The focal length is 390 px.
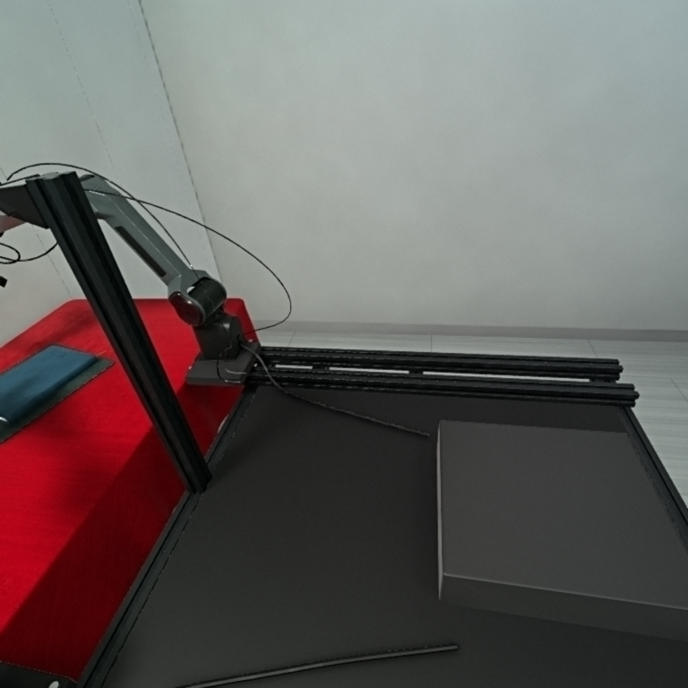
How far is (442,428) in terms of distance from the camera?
59.5 cm

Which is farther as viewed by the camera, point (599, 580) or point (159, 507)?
point (159, 507)

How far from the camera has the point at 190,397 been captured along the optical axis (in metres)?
0.877

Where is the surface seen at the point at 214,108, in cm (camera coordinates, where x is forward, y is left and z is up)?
(174.9, 57.4, 104.2)

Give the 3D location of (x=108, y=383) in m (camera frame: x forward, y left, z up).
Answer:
(0.875, 0.522, -0.088)

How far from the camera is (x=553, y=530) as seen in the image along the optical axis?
17.95 inches

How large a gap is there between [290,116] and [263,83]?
0.519 feet

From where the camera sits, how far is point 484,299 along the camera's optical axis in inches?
80.81

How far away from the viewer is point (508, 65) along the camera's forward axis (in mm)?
1482

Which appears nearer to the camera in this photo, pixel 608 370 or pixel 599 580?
pixel 599 580

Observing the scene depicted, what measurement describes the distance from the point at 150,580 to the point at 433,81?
179.9 cm

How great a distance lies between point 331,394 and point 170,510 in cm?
41.5

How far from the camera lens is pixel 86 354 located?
37.06 inches

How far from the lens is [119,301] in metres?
0.440

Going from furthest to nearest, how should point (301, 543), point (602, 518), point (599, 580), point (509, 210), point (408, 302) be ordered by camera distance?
point (408, 302)
point (509, 210)
point (301, 543)
point (602, 518)
point (599, 580)

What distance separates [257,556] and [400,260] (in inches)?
66.50

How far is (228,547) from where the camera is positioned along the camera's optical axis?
1.786 ft
